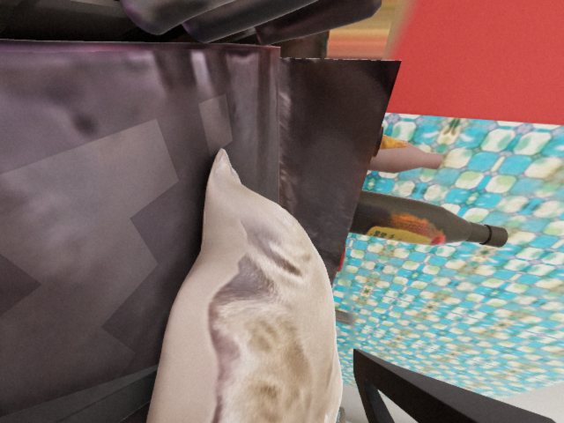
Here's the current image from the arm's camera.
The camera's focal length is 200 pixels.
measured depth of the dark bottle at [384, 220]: 324 mm
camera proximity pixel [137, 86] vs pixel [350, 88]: pixel [137, 86]
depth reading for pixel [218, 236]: 110 mm
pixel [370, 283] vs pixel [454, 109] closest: pixel [454, 109]
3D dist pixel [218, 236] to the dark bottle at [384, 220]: 292 mm
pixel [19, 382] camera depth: 61 mm
